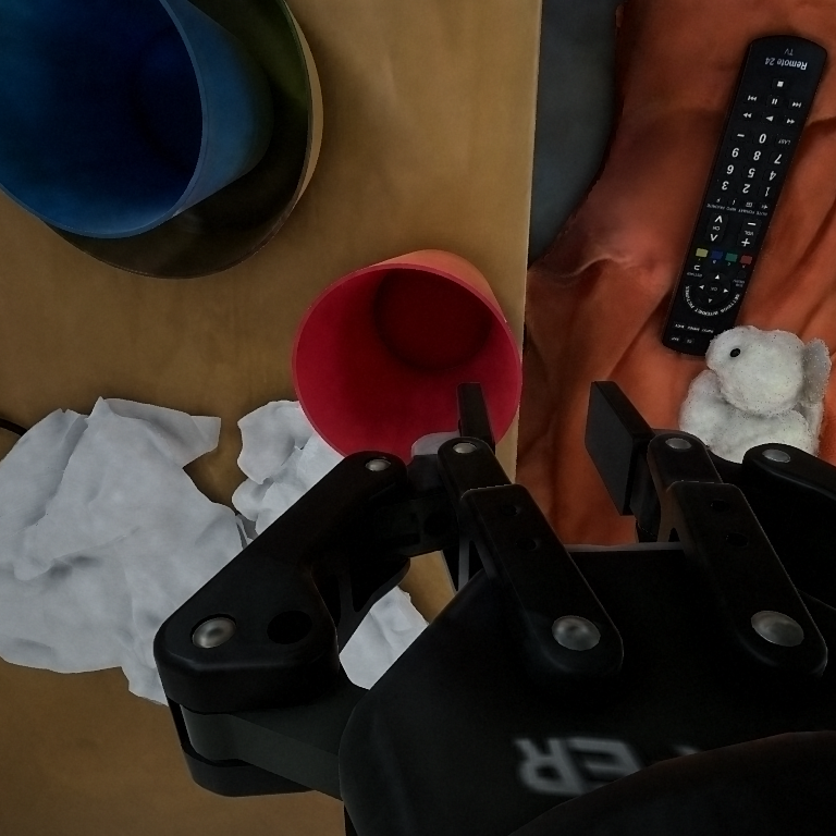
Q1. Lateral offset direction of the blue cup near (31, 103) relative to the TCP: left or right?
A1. Left.

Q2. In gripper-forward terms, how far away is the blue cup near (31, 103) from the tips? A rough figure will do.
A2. 0.07 meters.

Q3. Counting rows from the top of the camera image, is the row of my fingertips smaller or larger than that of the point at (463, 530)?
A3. Smaller.

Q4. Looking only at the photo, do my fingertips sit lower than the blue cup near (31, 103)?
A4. Yes.

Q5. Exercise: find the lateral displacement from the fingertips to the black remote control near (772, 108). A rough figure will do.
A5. Right 0.20 meters.

